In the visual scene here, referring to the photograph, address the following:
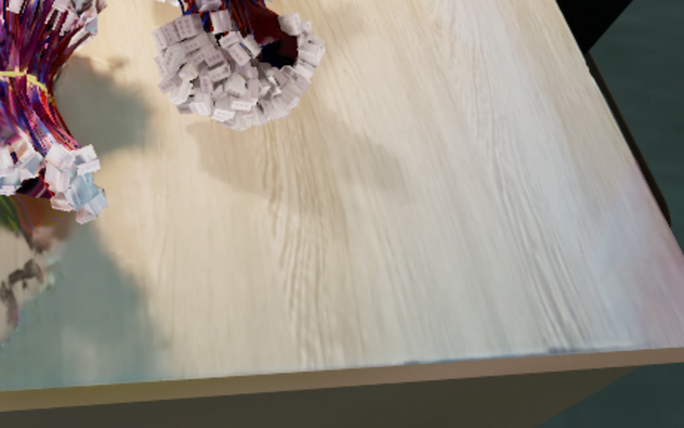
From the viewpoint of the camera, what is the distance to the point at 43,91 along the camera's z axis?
1.102 feet

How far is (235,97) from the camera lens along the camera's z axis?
373 mm

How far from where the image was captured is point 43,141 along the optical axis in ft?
1.012

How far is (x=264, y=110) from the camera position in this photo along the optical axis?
0.395 meters

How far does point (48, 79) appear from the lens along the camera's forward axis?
1.128 ft

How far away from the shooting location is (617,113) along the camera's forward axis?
120.6 centimetres

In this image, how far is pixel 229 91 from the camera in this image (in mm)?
369

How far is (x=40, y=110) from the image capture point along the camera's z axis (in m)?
0.327

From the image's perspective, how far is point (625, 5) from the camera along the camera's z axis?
0.995 metres
